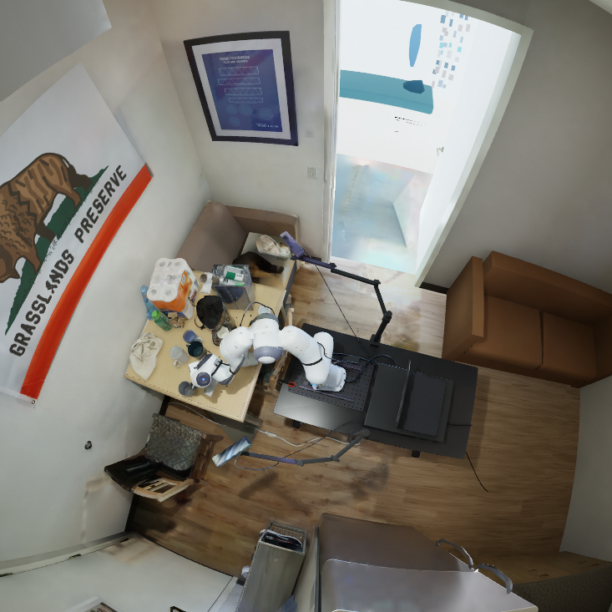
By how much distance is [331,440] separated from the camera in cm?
236.9

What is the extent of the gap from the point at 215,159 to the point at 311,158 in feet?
2.483

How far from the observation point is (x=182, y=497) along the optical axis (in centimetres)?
215.8

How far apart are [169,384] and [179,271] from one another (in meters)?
0.722

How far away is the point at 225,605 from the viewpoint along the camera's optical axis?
1364 mm

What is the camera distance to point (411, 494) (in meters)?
2.130

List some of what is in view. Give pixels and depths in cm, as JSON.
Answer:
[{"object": "flat dark box", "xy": [381, 414], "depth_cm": 163.0}, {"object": "laptop", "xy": [421, 407], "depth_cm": 161.6}, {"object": "paper roll pack", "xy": [163, 285], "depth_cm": 180.5}, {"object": "beige cloth bag", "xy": [149, 350], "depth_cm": 186.3}]

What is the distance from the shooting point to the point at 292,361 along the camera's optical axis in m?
1.873

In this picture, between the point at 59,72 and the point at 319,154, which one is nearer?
the point at 59,72

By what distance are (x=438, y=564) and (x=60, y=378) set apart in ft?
6.991

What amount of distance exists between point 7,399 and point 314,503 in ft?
7.228

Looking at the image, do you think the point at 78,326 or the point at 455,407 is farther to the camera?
the point at 455,407

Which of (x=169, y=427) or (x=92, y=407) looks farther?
(x=169, y=427)

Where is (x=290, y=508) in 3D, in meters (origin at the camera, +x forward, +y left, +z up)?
(2.130, 0.122, -1.605)

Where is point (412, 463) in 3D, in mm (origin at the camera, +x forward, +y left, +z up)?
(2246, -882, -1293)

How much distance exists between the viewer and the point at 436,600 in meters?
0.645

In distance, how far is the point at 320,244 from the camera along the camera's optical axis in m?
2.799

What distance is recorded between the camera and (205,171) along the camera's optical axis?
2276 mm
